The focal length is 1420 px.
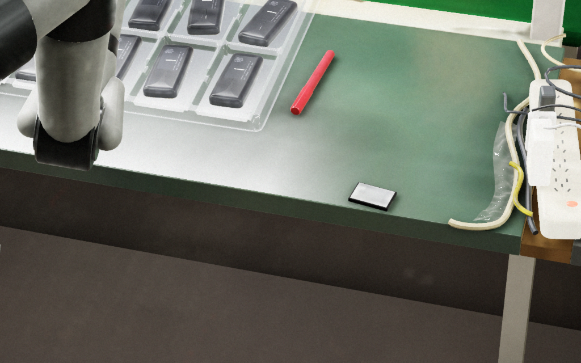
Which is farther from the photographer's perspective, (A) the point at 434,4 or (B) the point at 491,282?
(B) the point at 491,282

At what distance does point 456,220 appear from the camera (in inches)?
67.03

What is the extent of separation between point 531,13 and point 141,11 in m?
0.557

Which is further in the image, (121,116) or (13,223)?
(13,223)

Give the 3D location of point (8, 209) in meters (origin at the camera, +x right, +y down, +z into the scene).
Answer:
(-0.560, 0.055, 2.825)

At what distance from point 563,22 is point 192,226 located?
1.001 m

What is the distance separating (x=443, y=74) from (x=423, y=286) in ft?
2.581

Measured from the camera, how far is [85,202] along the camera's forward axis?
283.5cm

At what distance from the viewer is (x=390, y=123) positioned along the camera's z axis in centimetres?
184.6

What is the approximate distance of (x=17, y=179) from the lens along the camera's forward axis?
289.3cm

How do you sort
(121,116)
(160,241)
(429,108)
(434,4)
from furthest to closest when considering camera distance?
1. (160,241)
2. (434,4)
3. (429,108)
4. (121,116)

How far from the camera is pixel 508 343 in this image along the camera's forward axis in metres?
2.383

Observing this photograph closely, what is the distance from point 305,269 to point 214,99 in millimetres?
855

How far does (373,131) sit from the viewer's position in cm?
183.5

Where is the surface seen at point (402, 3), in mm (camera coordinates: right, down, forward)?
(162, -258, 2065)

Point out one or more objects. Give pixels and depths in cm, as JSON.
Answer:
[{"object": "cream cord", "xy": [485, 227], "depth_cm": 168.2}, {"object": "white charger", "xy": [543, 159], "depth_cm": 167.1}]

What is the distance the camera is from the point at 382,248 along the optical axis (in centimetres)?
271.2

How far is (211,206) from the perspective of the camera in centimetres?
281.6
